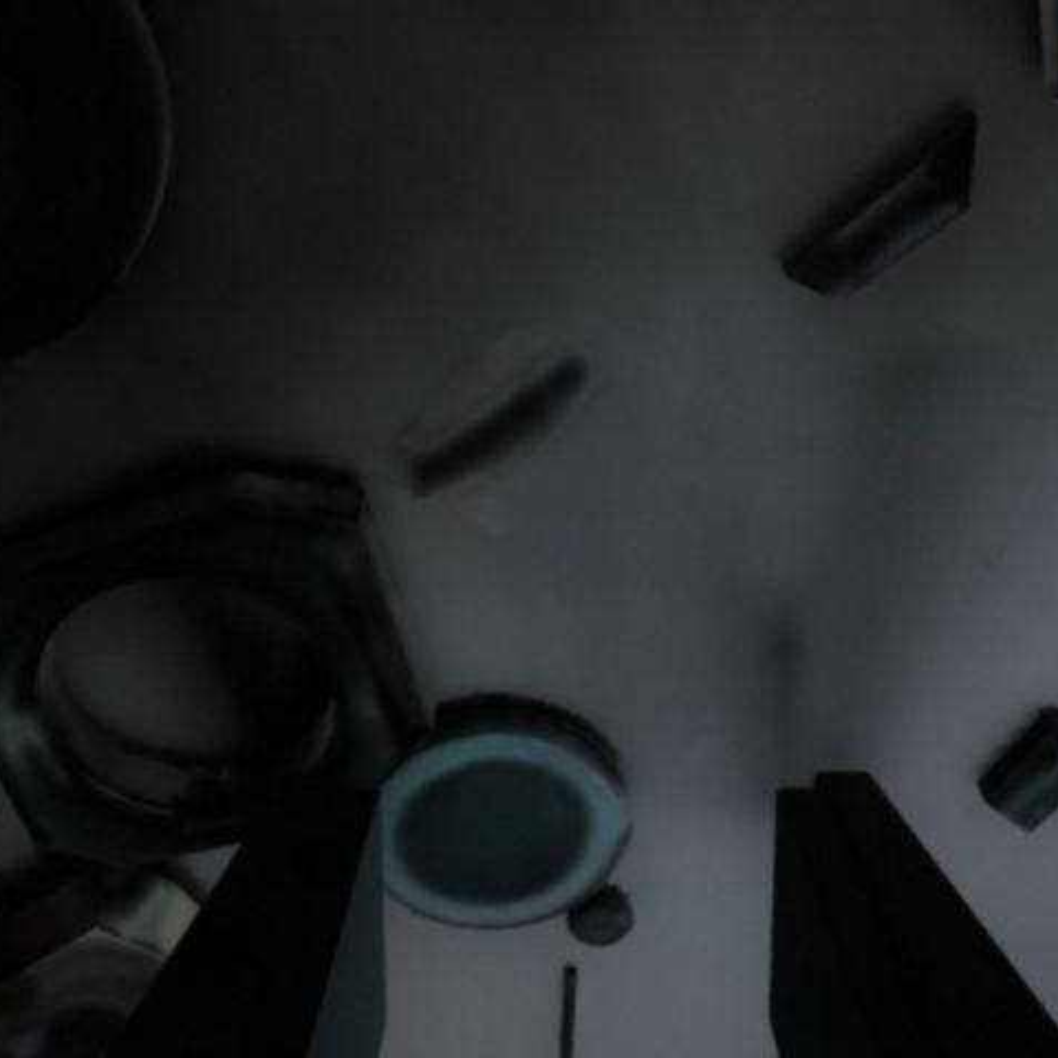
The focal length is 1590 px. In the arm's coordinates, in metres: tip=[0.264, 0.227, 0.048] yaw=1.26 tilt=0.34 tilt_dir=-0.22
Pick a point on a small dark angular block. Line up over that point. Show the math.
Small dark angular block: at (1030, 783)
Going straight down, the gripper lands at: (570, 785)
Offset right in the picture ≈ 0.039 m
Offset up in the picture ≈ -0.001 m
Picture right, in the arm's axes = (cos(yaw), sin(yaw)) = (cos(1.26), sin(1.26)) = (0.306, 0.952)
Picture up, in the arm's axes = (-sin(yaw), cos(yaw)) = (-0.952, 0.306)
Move = offset right × picture right + offset up × picture up = 0.039 × (0.306, 0.952) + (-0.001) × (-0.952, 0.306) = (0.013, 0.037) m
Goal = tip + move = (0.264, 0.227) + (0.013, 0.037) = (0.277, 0.264) m
Length of the move = √(0.013² + 0.037²) = 0.039 m
Already lined up (within 0.02 m)? 0.039 ≥ 0.02, so no
